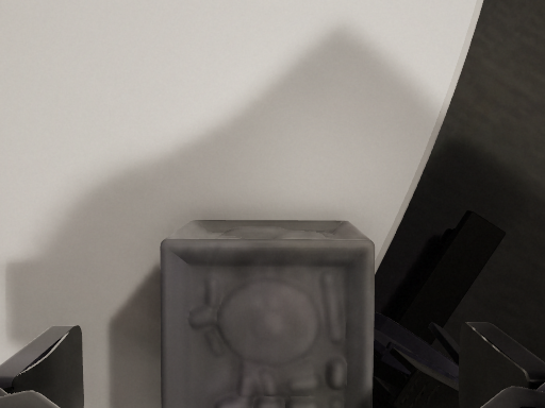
<question>Is the spot at pixel (32, 77) further left than the gripper is?</question>
<answer>Yes</answer>
<question>Is the spot at pixel (23, 74) further left than the gripper is?</question>
<answer>Yes</answer>
<question>Robot self-check: advance 3 centimetres in gripper direction; still short of the spot at pixel (23, 74)?</question>
<answer>Yes</answer>
<question>Measured only along the gripper's pointing direction, how far away from the fingertips is the spot at pixel (32, 77)? Roughly is fine. Spell it out.</question>
<answer>Six centimetres</answer>
<question>fingertips—the spot at pixel (304, 355) distance? Roughly is fine. Spell it out.</question>
<answer>One centimetre</answer>
